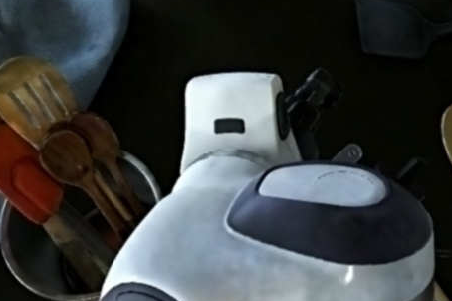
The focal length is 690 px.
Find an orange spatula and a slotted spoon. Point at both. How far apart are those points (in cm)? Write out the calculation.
Orange spatula: at (40, 204), depth ≈ 61.3 cm
Slotted spoon: at (18, 68), depth ≈ 57.8 cm
Gap in the image plane ≈ 12.0 cm
Depth gap = 61.3 - 57.8 = 3.5 cm
Straight-line distance = √(gap in the image plane² + depth gap²) = √(12.0² + 3.5²) = 12.5 cm
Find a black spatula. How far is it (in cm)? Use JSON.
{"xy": [407, 26], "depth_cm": 88.0}
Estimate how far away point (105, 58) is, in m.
0.832
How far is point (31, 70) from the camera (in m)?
0.584
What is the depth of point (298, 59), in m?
0.866
